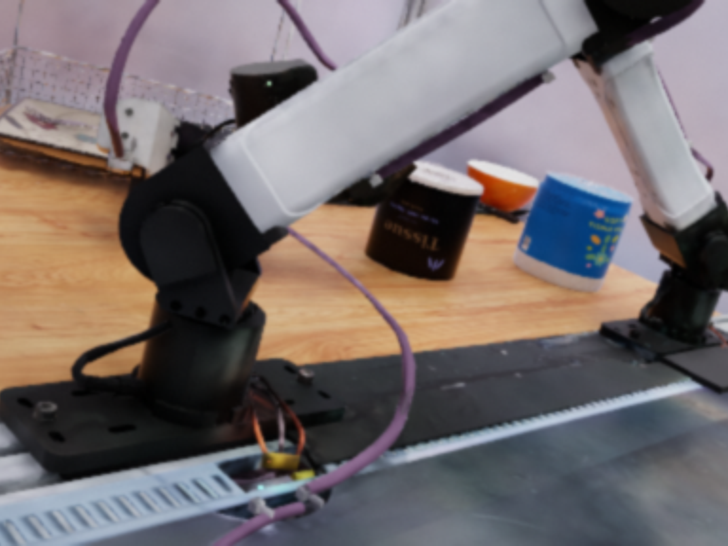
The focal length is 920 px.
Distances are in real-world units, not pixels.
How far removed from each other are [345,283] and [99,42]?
617mm

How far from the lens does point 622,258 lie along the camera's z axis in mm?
1352

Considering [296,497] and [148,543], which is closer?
[148,543]

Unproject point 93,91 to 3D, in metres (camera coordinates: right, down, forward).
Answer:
(-0.374, -0.251, 1.285)

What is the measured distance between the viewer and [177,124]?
80.4cm

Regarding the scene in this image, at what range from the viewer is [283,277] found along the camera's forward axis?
2.726ft

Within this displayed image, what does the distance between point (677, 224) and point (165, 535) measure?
0.630 m

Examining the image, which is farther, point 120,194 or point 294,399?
point 120,194

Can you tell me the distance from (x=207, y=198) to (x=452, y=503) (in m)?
0.219

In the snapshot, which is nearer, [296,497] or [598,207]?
[296,497]

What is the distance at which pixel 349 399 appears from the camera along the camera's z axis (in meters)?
0.620

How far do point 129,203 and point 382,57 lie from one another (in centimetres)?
14.7

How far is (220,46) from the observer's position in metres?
1.394

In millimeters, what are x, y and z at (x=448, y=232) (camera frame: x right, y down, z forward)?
(86, -41, 930)

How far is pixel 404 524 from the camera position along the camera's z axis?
0.485m

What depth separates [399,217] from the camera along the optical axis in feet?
3.052

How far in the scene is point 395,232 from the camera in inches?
36.79

